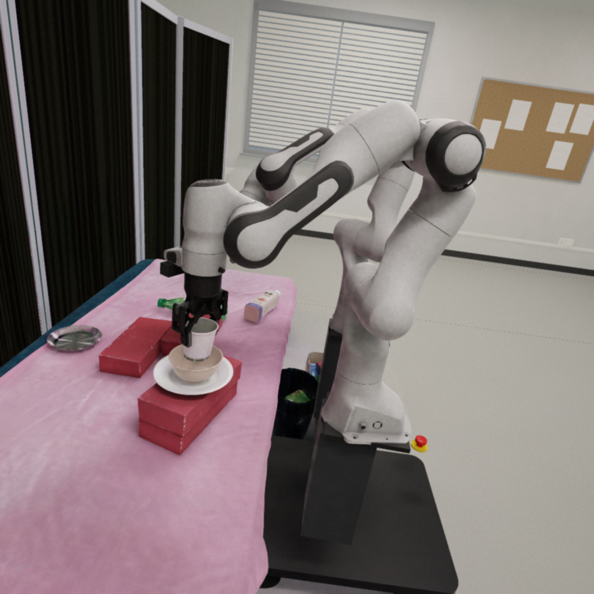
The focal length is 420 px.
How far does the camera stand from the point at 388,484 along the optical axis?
63.13 inches

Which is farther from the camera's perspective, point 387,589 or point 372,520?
point 372,520

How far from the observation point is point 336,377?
39.24 inches

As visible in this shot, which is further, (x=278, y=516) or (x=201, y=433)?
(x=278, y=516)

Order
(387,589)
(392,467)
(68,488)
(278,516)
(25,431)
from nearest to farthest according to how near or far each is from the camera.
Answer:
(68,488) < (25,431) < (387,589) < (278,516) < (392,467)

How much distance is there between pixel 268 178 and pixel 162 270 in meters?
0.432

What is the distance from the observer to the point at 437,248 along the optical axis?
839mm

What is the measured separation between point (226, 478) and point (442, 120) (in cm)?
80.5

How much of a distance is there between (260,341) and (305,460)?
0.609m

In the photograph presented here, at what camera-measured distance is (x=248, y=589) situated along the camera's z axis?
2.167ft

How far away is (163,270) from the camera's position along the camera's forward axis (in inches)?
33.48

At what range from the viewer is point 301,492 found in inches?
59.73

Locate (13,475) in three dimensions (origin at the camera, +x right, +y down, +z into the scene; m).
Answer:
(-0.534, 0.336, 0.784)

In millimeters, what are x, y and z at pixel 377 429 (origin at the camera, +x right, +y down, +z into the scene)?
(191, 315, 992)

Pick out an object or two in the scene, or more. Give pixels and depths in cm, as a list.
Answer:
- red brick (140, 354): 110.8 cm
- silver metal plate (89, 335): 125.7 cm
- milk tea bottle (259, 305): 146.3 cm

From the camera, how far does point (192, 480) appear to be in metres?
0.826

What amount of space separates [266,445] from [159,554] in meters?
0.312

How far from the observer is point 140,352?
1.118 metres
